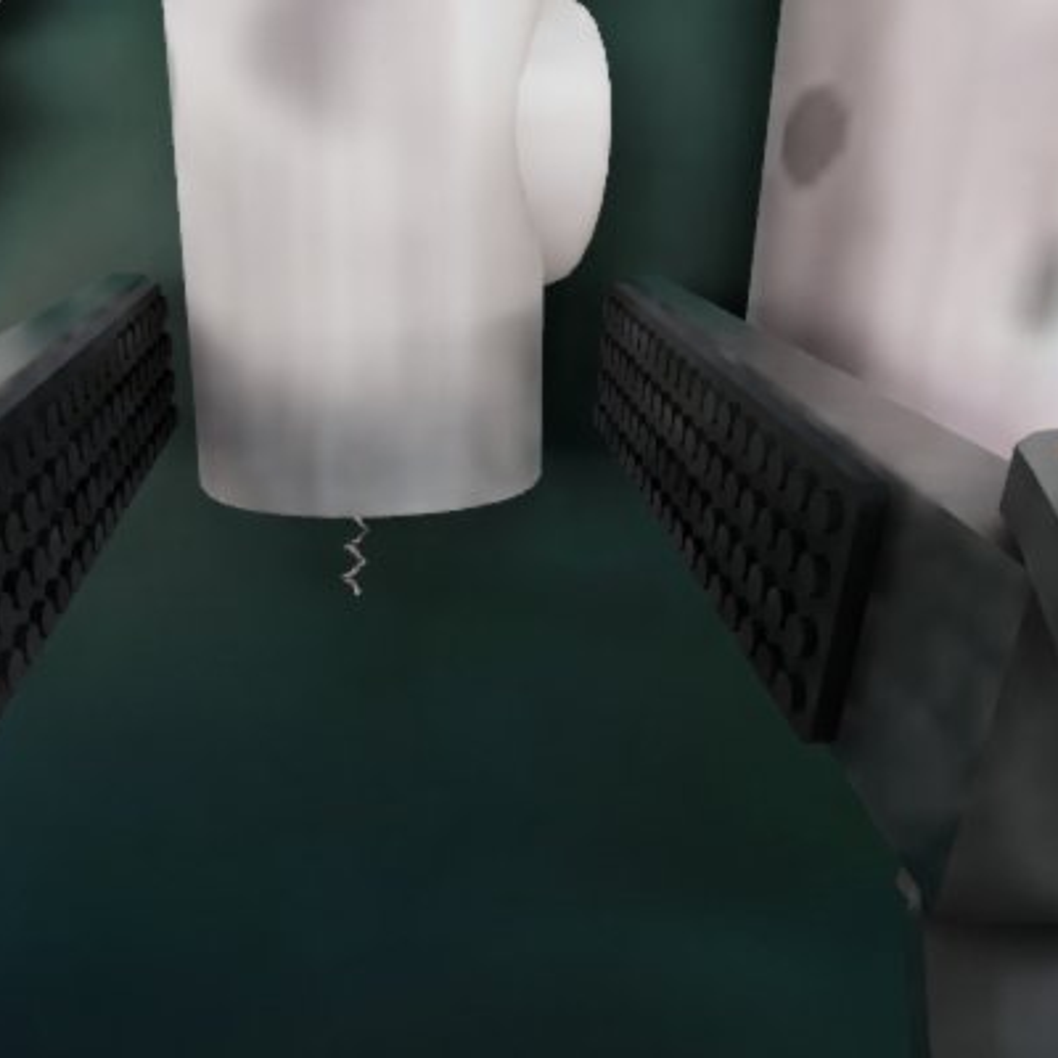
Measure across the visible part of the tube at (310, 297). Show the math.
True size: about 4.2 cm
Edges: (185, 297), (542, 297)
Size in pixels = 542 - 185 = 357 px
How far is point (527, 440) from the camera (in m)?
0.118
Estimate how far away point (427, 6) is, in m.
0.097
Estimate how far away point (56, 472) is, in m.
0.082
